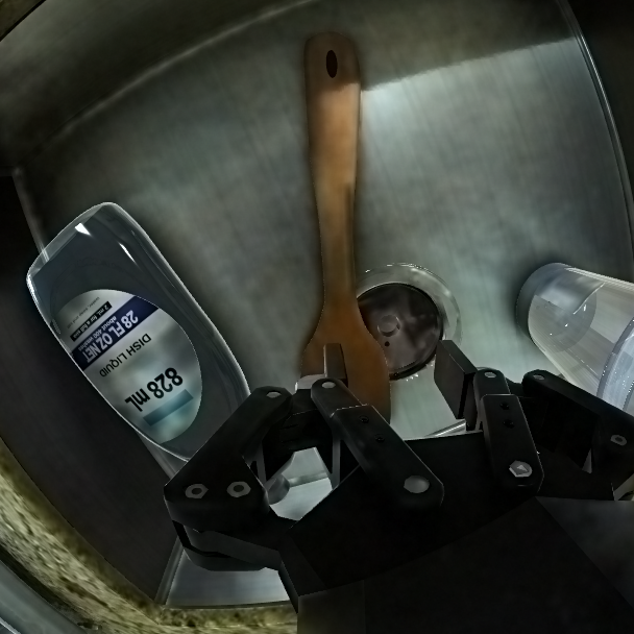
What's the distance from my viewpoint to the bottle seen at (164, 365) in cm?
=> Around 25 cm
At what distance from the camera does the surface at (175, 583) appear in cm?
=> Around 26 cm
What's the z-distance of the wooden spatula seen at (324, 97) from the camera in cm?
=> Around 22 cm
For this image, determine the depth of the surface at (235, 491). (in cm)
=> Around 8 cm
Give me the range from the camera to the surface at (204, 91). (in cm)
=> Around 23 cm
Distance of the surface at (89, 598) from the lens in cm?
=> Around 22 cm
